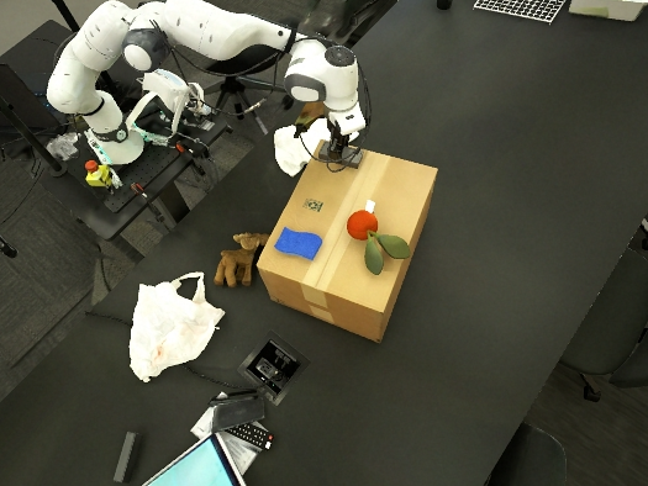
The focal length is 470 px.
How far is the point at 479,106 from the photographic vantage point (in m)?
1.802

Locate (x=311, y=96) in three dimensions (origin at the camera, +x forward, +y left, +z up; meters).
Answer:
(1.138, 0.033, 0.355)

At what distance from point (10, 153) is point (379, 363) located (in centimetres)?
154.5

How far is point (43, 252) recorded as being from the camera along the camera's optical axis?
2.485 m

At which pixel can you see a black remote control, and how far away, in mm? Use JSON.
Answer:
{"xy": [263, 436], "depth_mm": 1274}

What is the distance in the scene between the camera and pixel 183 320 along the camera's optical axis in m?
1.413

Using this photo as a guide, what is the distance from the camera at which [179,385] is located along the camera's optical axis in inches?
53.84

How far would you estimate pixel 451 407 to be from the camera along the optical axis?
4.290 feet

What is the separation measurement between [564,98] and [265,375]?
1445 millimetres

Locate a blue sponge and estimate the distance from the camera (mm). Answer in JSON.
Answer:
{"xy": [288, 241], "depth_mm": 1261}

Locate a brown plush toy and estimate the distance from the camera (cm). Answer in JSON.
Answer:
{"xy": [226, 263], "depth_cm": 148.2}

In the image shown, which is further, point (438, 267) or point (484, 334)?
point (438, 267)

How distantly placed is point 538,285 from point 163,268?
1.186m

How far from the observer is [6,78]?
143.7 centimetres

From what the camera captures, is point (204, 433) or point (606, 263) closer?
point (204, 433)

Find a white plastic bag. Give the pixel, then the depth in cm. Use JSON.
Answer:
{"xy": [180, 341], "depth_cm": 130.7}

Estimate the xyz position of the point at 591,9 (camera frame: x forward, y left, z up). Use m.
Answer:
(1.953, -1.037, 0.915)

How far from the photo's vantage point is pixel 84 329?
57.77 inches

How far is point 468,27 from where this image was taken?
200.8 centimetres

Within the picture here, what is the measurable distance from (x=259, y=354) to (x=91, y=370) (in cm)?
53.6

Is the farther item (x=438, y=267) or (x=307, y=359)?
(x=438, y=267)
